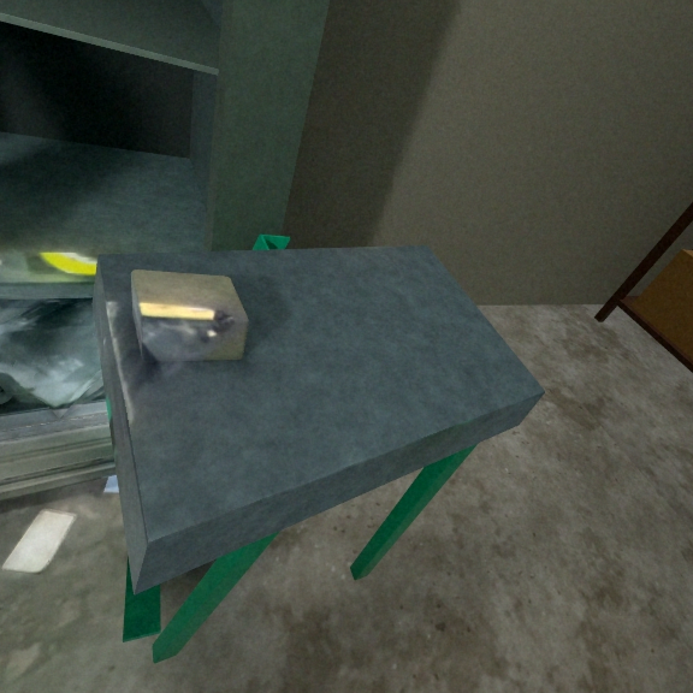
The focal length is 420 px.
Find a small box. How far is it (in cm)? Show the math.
Location: (167, 326)
Edge pixels: (133, 316), (245, 313)
Apparent size = √((245 − 133)² + (316 − 313)²) = 112 px
Physical size ≈ 7.6 cm
Depth = focal length × physical size / apparent size = 420 × 7.6 / 112 = 28.5 cm
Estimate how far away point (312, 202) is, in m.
1.07
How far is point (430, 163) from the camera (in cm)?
112.7
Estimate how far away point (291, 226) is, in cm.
109.1
